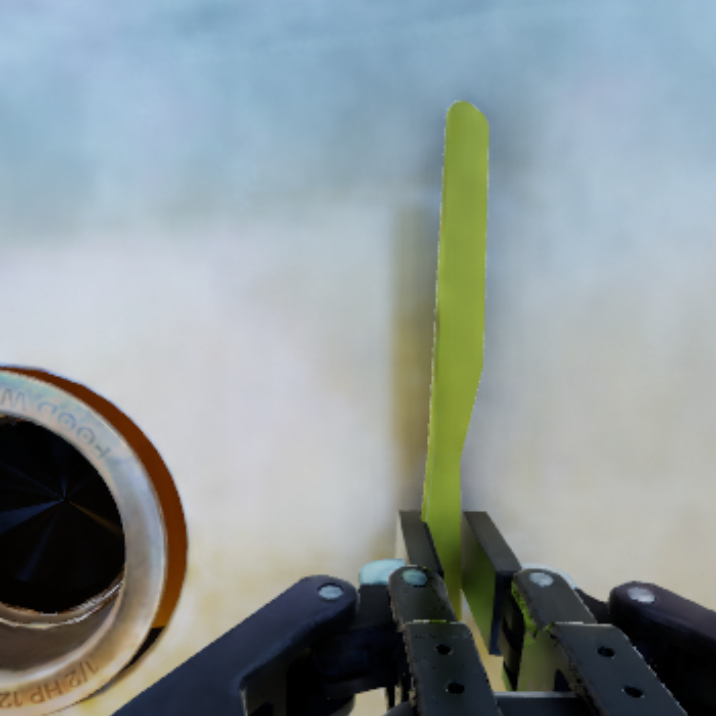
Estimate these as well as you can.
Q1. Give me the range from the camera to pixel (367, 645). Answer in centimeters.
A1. 11.1 centimeters

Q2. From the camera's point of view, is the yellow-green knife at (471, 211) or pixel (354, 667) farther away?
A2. The yellow-green knife at (471, 211)

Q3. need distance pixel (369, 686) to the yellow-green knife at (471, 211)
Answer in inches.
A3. 4.4 inches

